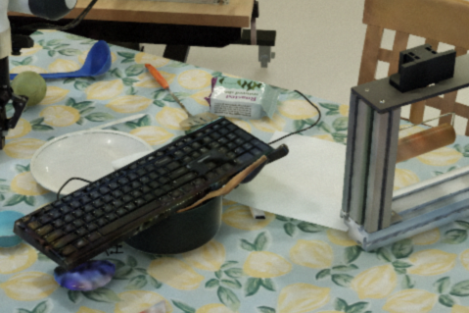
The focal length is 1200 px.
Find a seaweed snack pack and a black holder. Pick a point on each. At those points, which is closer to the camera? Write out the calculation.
Seaweed snack pack: pixel (238, 96), depth ≈ 227.8 cm
Black holder: pixel (420, 59), depth ≈ 182.7 cm
Comparison: 182.7 < 227.8
Closer: black holder
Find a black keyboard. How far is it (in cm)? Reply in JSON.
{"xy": [160, 179], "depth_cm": 191.0}
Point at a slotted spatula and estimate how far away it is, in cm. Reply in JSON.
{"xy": [149, 66], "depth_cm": 243.3}
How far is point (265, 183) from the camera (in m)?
2.062
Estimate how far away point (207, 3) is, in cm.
277.0
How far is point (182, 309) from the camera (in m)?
1.795
